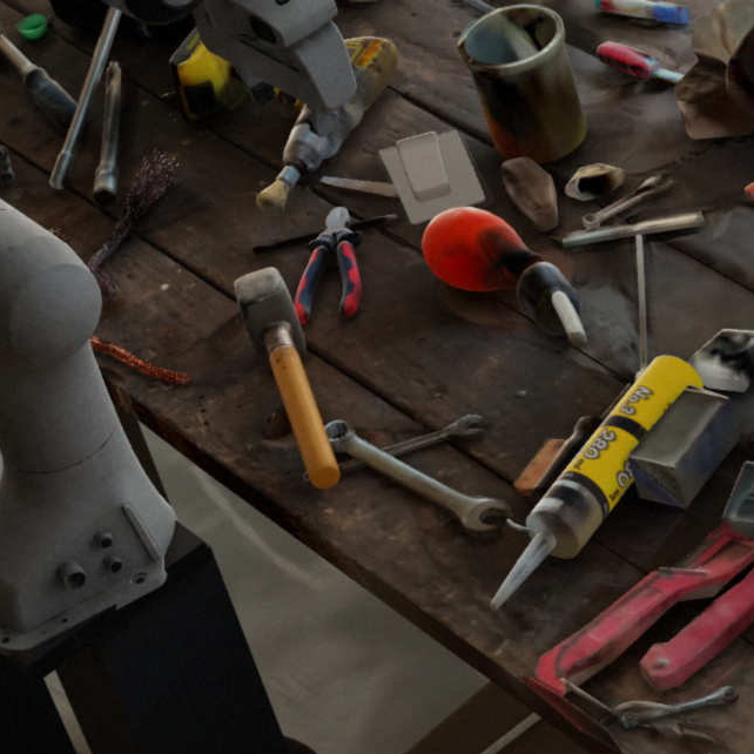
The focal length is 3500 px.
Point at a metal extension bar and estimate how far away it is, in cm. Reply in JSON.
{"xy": [105, 184], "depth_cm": 369.6}
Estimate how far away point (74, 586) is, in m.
3.168
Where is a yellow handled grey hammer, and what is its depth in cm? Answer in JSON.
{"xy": [270, 298], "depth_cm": 336.8}
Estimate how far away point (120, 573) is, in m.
3.205
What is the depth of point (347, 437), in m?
3.299
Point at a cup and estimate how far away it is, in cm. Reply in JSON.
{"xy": [537, 56], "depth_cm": 349.7}
